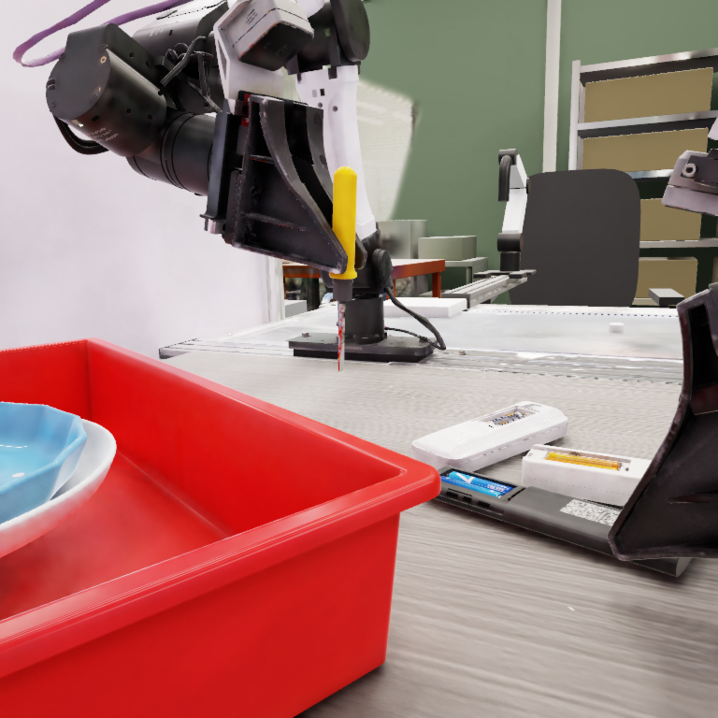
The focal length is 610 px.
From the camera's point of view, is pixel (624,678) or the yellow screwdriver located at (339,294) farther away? The yellow screwdriver located at (339,294)
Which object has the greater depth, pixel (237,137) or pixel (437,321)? Pixel (437,321)
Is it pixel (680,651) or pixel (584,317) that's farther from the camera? Pixel (584,317)
